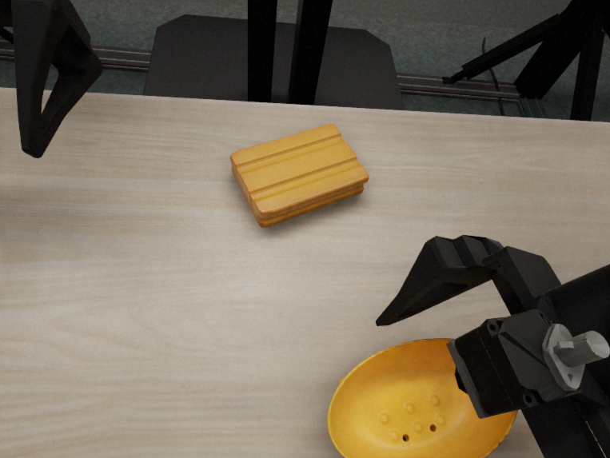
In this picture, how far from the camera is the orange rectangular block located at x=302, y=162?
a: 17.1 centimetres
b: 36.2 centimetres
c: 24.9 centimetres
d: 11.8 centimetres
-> b: 36.2 centimetres
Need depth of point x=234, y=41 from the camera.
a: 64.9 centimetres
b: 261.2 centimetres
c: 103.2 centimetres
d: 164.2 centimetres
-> c: 103.2 centimetres
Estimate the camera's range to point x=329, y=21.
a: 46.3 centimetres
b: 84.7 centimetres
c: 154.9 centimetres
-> c: 154.9 centimetres
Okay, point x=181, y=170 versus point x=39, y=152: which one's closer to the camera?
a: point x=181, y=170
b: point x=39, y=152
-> b: point x=39, y=152
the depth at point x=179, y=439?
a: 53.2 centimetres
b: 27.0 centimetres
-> b: 27.0 centimetres
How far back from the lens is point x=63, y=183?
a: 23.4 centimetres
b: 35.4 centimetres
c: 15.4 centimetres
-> b: 35.4 centimetres
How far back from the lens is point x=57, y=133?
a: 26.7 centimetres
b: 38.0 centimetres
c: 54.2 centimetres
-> b: 38.0 centimetres
